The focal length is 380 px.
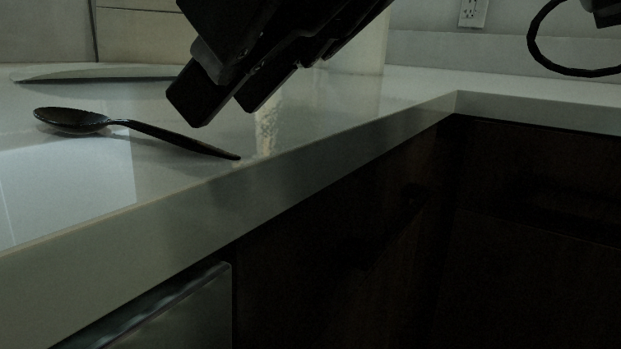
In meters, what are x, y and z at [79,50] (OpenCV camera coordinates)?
(-0.401, -0.216, 0.653)

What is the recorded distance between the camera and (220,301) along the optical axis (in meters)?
0.20

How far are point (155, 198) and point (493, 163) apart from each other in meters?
0.57

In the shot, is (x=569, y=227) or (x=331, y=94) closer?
(x=331, y=94)

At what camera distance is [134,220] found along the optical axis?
0.14 metres

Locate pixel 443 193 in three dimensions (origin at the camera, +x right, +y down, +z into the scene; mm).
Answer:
(238, 34, 671)

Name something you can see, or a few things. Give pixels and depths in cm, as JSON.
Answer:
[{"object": "black spoon", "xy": [68, 121], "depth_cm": 23.2}, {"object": "cabinet door", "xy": [369, 308], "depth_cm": 48.2}, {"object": "drawer", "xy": [560, 181], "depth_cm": 55.0}, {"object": "white paper sheet", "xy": [67, 71], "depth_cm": 39.6}]

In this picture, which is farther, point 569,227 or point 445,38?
point 445,38

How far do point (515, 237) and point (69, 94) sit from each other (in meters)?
0.64

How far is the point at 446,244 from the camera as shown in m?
0.69

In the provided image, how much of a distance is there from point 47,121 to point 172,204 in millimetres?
118

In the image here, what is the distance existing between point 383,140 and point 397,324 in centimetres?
44.8

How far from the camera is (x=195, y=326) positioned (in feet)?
0.60

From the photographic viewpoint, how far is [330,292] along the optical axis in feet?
1.15

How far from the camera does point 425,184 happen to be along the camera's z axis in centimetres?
60.3

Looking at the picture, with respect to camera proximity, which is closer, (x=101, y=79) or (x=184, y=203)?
(x=184, y=203)

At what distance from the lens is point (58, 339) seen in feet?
0.40

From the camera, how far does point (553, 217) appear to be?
0.57 meters
